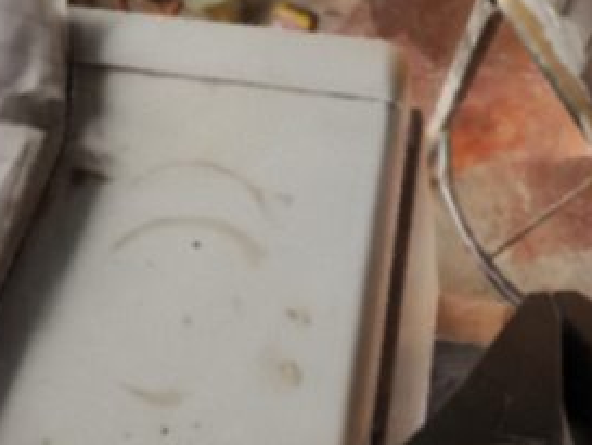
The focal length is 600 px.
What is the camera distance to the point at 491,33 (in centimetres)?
51.9

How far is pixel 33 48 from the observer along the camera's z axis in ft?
0.787

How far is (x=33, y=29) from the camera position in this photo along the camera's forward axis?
24.1cm

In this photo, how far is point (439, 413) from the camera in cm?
6.1

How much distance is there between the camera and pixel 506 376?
0.217ft

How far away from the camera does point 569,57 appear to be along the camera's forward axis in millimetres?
390
